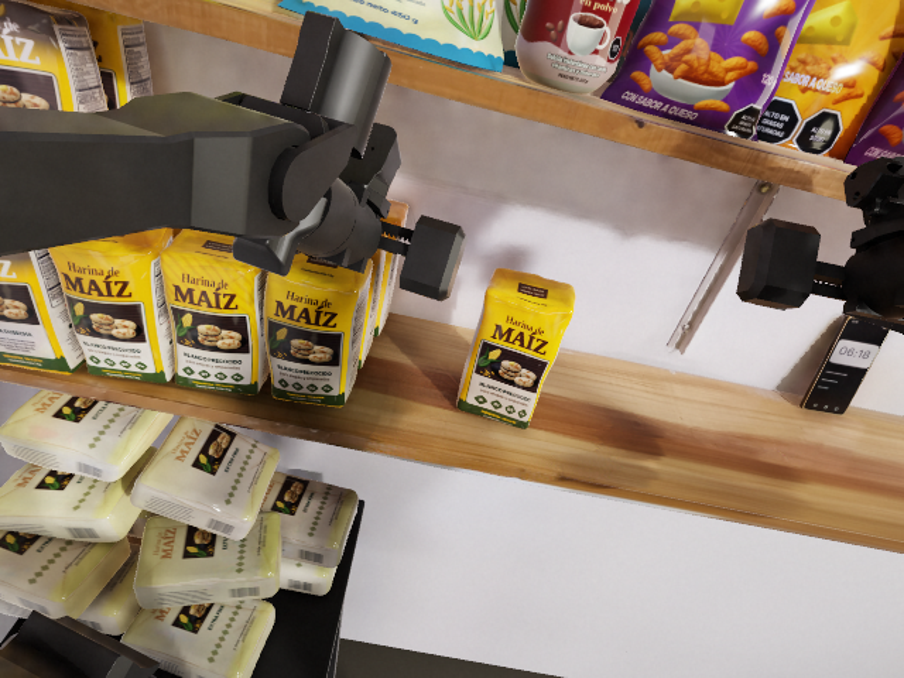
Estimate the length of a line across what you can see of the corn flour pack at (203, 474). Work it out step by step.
Physical size ≈ 14.6 cm
Edge pixels: (154, 455), (262, 498)
Size in pixels = √((262 - 154)² + (498 - 455)²) = 116 px
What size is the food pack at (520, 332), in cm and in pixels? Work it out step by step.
Physical size ≈ 20.2 cm
Edge pixels: (495, 420), (537, 274)
Size in pixels = √((537 - 495)² + (420 - 274)²) = 152 px
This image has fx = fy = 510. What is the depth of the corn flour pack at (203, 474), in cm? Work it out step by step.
Distance from the camera = focal length · physical size / size in pixels = 510 · 14.6 / 116 = 64.2 cm
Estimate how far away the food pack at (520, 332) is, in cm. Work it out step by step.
Distance from the camera = focal length · physical size / size in pixels = 510 · 20.2 / 152 = 67.8 cm
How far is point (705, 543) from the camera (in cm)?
112.7
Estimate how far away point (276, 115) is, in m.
0.279
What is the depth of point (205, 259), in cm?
53.9
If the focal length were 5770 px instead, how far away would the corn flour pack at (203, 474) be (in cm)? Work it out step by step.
Distance from the camera = focal length · physical size / size in pixels = 5770 · 14.6 / 116 = 726.2 cm
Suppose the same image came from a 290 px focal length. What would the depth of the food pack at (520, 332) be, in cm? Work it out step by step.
Distance from the camera = focal length · physical size / size in pixels = 290 · 20.2 / 152 = 38.5 cm
